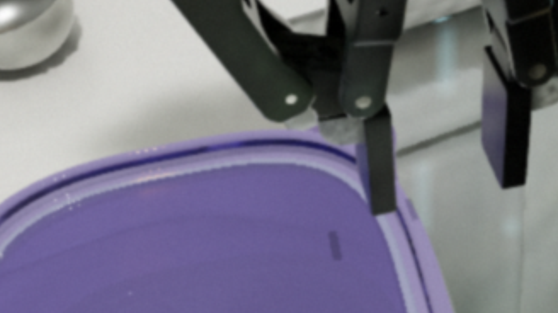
Looking at this photo, what's the depth of point (121, 7)?
Answer: The depth is 58.1 cm.
Looking at this photo, what's the depth of point (552, 38)?
Answer: The depth is 26.9 cm.
Looking at this photo, what's the depth of point (286, 82)?
Answer: The depth is 26.5 cm.
Looking at this photo, what's the depth of point (354, 113)?
Answer: The depth is 27.5 cm.
Looking at this photo, what's the depth of point (371, 206)?
Answer: The depth is 30.3 cm.
Looking at this photo, what's the depth of point (14, 133)?
Answer: The depth is 51.6 cm.
